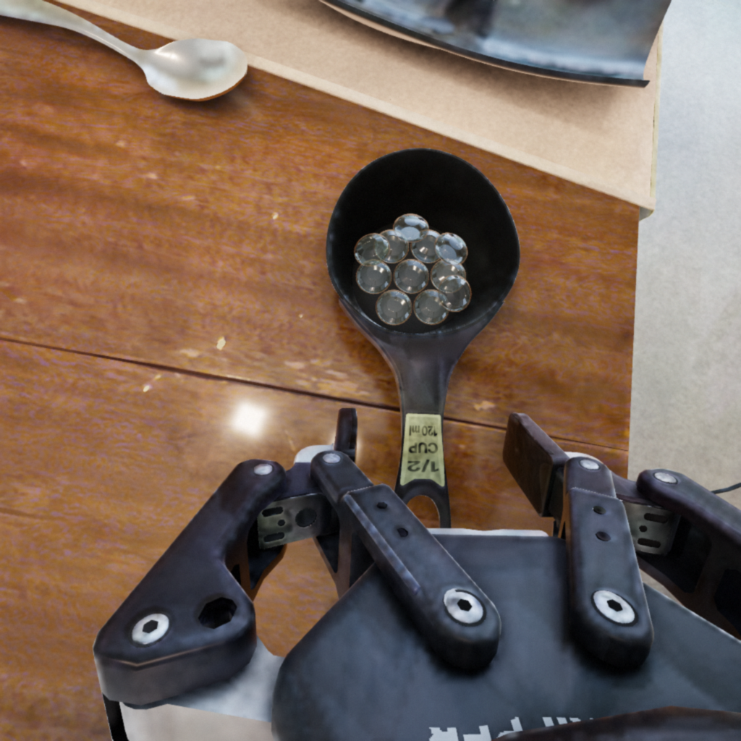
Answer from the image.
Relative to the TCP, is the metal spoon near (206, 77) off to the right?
no
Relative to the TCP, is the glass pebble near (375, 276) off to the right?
no
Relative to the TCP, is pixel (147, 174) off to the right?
no
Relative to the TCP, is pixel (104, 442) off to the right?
no
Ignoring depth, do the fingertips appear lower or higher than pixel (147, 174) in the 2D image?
lower
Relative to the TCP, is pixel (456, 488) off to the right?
yes
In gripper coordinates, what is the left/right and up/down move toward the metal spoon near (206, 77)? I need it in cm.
left 11.0 centimeters, then up 15.5 centimeters
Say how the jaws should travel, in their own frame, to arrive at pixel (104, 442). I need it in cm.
left 14.5 centimeters, then down 1.6 centimeters, then forward 2.0 centimeters
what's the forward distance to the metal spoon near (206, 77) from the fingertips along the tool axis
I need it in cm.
11.3 centimeters
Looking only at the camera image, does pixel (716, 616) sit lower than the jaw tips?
yes
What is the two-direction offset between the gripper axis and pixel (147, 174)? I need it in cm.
left 13.8 centimeters, then up 10.4 centimeters
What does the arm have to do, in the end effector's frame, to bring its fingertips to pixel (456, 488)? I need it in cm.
right 1.6 centimeters, then down 3.7 centimeters, then forward 1.2 centimeters
